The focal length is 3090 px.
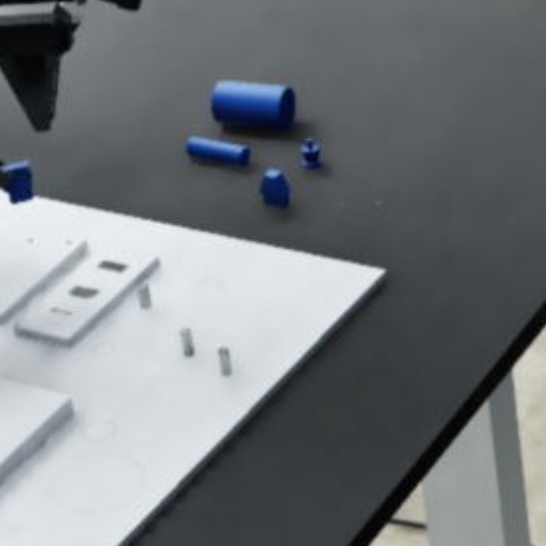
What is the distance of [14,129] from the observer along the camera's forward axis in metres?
2.474

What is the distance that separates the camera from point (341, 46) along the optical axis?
252.5 centimetres

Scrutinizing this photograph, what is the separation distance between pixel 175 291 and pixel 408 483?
0.282 meters

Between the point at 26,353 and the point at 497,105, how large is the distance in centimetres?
45.6

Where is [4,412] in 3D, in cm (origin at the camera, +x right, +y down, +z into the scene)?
(-18.0, 9.4, 209.2)

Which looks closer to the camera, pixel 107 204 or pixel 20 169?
pixel 20 169

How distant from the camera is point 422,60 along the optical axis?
8.158 feet

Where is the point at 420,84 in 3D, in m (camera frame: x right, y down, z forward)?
(0.117, -0.150, 2.453)

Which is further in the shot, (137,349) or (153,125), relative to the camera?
(153,125)

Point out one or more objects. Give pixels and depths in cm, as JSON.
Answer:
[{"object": "blue thick cylinder", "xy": [266, 105], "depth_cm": 240.1}, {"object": "white task board", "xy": [129, 368], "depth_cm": 214.4}]

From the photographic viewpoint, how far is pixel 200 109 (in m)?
2.463

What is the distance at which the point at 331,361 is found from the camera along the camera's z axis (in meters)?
2.131

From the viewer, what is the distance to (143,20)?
2610 millimetres

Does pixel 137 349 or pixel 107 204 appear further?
pixel 107 204

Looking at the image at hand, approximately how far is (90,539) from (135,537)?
0.096ft

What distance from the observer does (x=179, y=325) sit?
2.183 m

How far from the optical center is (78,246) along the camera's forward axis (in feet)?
7.472

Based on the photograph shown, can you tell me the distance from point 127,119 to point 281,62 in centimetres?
14.2
